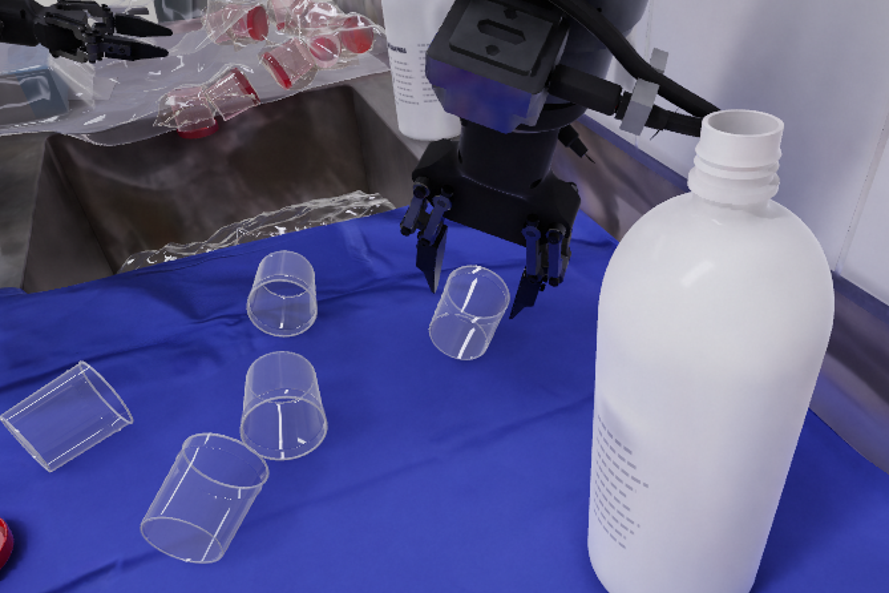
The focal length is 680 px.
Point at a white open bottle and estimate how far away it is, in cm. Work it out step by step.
Location: (686, 436)
Edge pixels: (598, 331), (810, 397)
Size in pixels = sqrt((810 - 598)^2 + (397 - 331)^2) = 222 px
Actual size: about 8.1 cm
Distance = focal length * actual size / size in pixels = 680 * 8.1 / 222 = 24.8 cm
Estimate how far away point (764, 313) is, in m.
0.218
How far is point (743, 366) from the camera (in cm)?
22.4
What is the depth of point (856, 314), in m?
0.384
